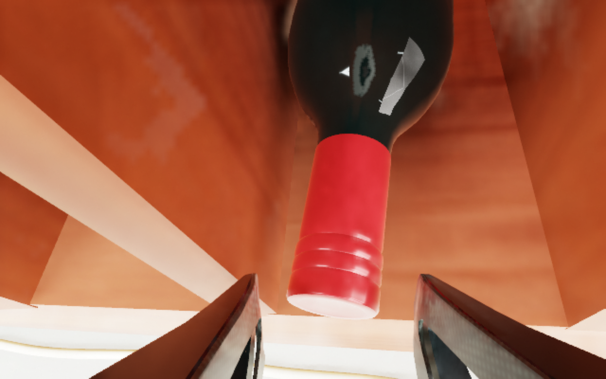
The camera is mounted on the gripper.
1. What would it take, sideways and vertically, for the arm to point at the spot at pixel (383, 124) (inches)?
0.7in right; 1.4in up
2. Determine if the end effector, advanced 4.2in along its pointing direction, would still be short of the spot at pixel (336, 63).
No
3. What is the two-direction offset between the gripper axis and the spot at pixel (379, 126) (inches)?
0.7in right; 1.4in up
4. pointing at the spot at pixel (336, 63): required horizontal and vertical move
[inches]
0.1in right; 2.2in up
5. What depth does the camera see the spot at pixel (383, 124) at (inches)?
5.1in
6. With 3.6in more along my pointing direction, would I still be short of the spot at pixel (379, 126)?
No
